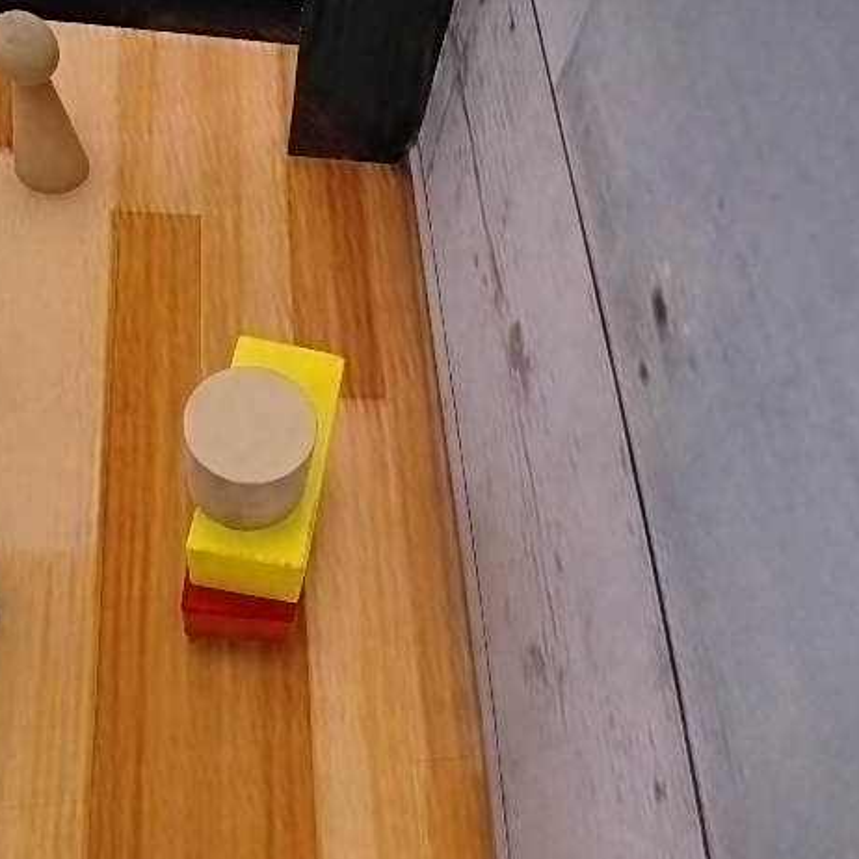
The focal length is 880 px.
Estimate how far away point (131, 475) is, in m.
0.270
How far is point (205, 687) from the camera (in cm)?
25.0
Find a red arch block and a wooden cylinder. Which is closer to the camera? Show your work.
Red arch block: pixel (235, 612), depth ~ 23.0 cm
Wooden cylinder: pixel (246, 408), depth ~ 19.0 cm
Depths: 19.0 < 23.0
Answer: wooden cylinder
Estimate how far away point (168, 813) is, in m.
0.235
